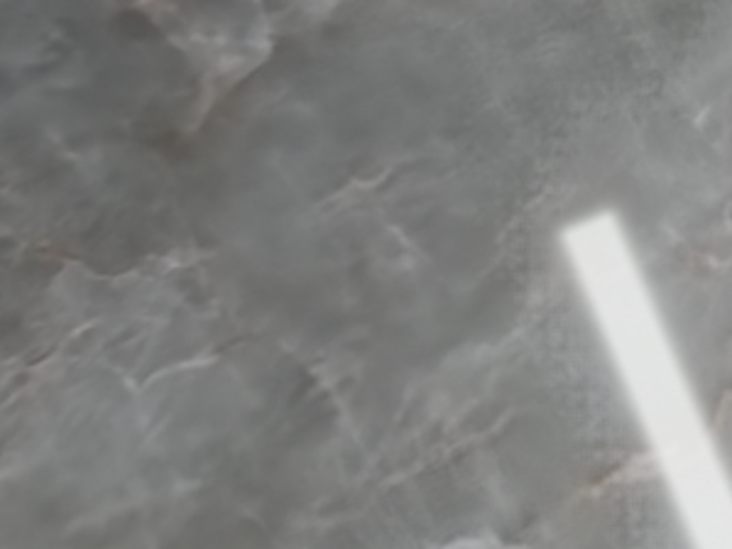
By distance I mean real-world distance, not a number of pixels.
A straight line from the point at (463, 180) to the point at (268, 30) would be 3.5 centimeters long.
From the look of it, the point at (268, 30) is 29.5 centimeters from the camera.
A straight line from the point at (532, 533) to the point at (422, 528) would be 1.7 centimeters long.
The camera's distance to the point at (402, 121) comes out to 30.1 centimeters.
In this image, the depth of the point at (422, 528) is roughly 29.0 centimeters.
